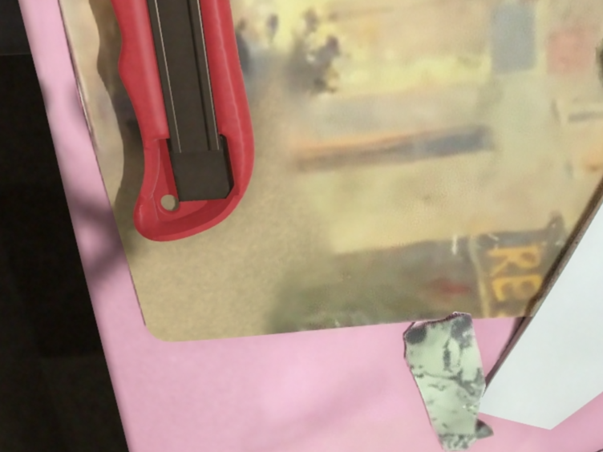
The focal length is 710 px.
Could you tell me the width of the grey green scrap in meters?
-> 0.028m.
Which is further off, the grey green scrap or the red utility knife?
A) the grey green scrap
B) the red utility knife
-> A
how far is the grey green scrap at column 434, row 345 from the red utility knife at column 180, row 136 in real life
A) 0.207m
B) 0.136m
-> B
